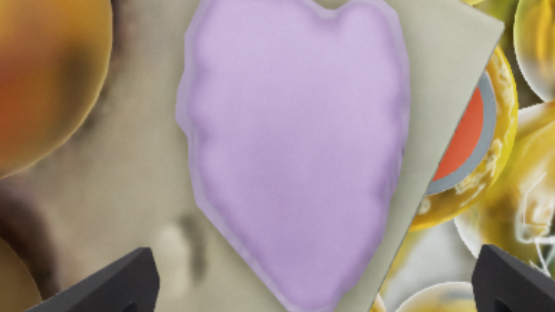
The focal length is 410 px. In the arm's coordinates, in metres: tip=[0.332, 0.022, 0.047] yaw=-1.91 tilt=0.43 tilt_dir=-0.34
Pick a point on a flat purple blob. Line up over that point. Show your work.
Flat purple blob: at (255, 112)
Where the gripper would land: (316, 227)
Gap right in the picture: about -0.023 m
Gap up in the picture: about 0.041 m
Picture right, in the arm's axes = (cos(yaw), sin(yaw)) = (cos(-1.91), sin(-1.91)) = (-0.333, -0.943)
Picture up, in the arm's axes = (-sin(yaw), cos(yaw)) = (0.943, -0.333)
Move = gap right * picture right + gap up * picture up = -0.023 * (-0.333, -0.943) + 0.041 * (0.943, -0.333) = (0.046, 0.008) m
Target = tip + move = (0.332, 0.022) + (0.046, 0.008) = (0.378, 0.030) m
Length of the move = sqrt(0.046^2 + 0.008^2) = 0.047 m
Lined up before moving (within 0.02 m)? 0.047 >= 0.02, so no
